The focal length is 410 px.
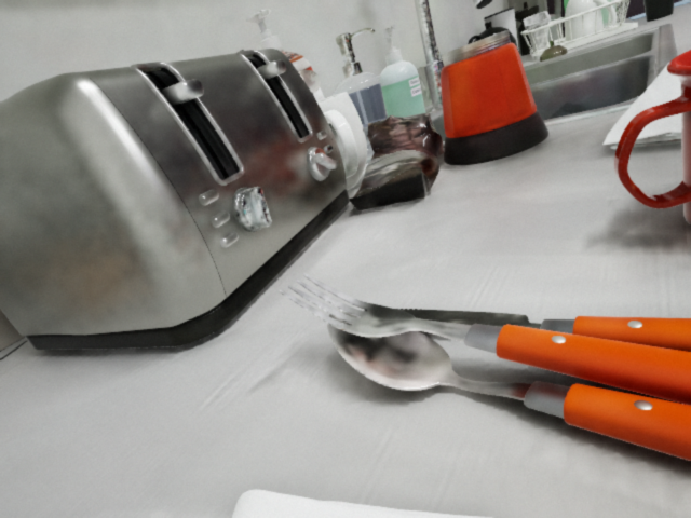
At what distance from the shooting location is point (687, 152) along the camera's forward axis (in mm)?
198

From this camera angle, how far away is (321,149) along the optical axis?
394 millimetres

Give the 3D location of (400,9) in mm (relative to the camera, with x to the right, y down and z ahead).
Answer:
(144, -658, 1077)

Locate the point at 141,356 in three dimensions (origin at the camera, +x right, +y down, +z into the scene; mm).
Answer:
(-144, 69, 289)

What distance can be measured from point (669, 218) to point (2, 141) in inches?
15.54

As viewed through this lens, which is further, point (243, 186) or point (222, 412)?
point (243, 186)

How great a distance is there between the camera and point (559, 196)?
300mm

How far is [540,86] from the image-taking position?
32.90 inches

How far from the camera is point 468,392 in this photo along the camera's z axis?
161 mm

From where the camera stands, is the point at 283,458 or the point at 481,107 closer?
the point at 283,458

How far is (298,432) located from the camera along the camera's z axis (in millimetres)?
172

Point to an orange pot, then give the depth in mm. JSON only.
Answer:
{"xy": [496, 85], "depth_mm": 419}

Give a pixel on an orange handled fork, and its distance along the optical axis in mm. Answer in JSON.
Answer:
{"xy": [621, 370], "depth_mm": 129}

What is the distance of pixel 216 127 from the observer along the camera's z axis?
29.5 cm

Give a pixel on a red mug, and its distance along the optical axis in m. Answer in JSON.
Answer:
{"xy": [658, 112], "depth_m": 0.191}

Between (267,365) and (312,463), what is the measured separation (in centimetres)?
8.0

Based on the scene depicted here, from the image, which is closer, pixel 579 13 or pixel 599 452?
pixel 599 452

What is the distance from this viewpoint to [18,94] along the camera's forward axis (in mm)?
244

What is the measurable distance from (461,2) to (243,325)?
1.535 m

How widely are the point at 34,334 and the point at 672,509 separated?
41.9 centimetres

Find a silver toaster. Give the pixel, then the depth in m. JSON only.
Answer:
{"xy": [117, 209], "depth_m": 0.236}
